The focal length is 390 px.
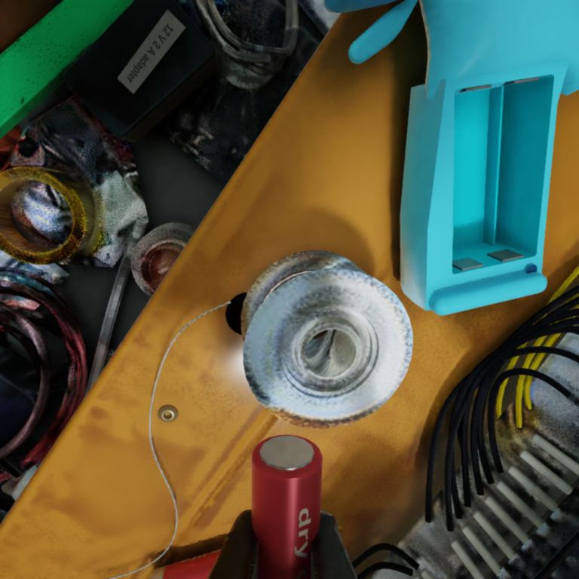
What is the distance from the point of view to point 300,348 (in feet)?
0.406

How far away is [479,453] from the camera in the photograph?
0.165 meters

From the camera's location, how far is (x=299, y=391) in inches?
5.04

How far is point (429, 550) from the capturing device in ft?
0.569

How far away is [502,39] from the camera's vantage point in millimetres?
102

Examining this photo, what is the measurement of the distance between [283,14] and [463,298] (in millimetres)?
205

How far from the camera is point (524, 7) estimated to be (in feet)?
0.324

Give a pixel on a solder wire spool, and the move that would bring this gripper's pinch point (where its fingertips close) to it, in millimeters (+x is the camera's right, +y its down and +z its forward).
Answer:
(363,327), offset (25, -42, 40)

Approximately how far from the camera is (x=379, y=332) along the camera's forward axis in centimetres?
12.6

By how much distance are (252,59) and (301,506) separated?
0.216m

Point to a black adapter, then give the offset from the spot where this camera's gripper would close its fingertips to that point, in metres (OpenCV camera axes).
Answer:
(166, 56), offset (-0.062, -0.174, 0.111)

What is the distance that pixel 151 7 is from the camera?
195mm

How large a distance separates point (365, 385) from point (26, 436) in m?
0.243

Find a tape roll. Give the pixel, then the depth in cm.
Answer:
(16,243), 22.7 cm

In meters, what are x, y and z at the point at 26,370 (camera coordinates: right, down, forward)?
(-0.180, 0.056, 0.271)

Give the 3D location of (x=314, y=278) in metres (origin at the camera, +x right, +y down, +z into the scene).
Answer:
(0.008, -0.003, 0.118)

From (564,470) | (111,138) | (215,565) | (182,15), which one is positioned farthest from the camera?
(111,138)

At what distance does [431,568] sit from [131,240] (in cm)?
23.6

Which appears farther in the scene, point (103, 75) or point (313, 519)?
point (103, 75)

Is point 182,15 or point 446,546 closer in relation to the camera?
point 446,546
